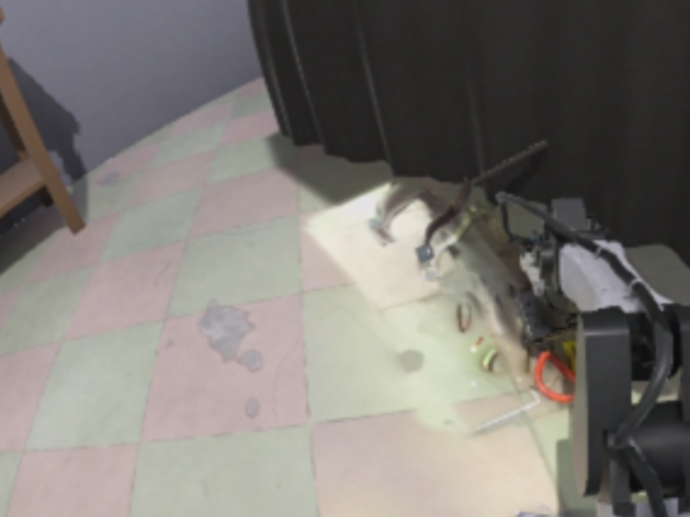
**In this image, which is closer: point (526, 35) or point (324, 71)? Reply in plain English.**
That would be point (526, 35).

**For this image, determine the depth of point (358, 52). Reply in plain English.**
Approximately 112.7 centimetres.

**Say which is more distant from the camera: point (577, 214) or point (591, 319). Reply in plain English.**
Point (577, 214), it's more distant.

